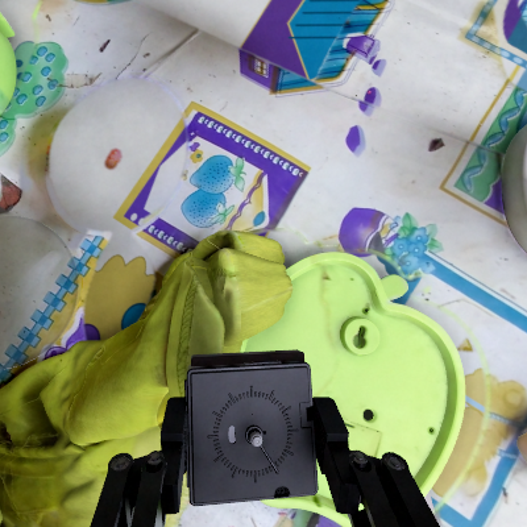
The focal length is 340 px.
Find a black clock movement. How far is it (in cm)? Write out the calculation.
Location: (256, 406)
Endpoints: (187, 430), (313, 422)
Size in the image = √((313 − 187)² + (430 − 422)²) = 126 px
Physical size ≈ 4.6 cm
Depth = focal length × physical size / size in the image = 340 × 4.6 / 126 = 12.4 cm
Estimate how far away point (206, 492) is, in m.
0.118
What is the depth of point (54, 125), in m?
0.289
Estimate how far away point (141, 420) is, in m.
0.209
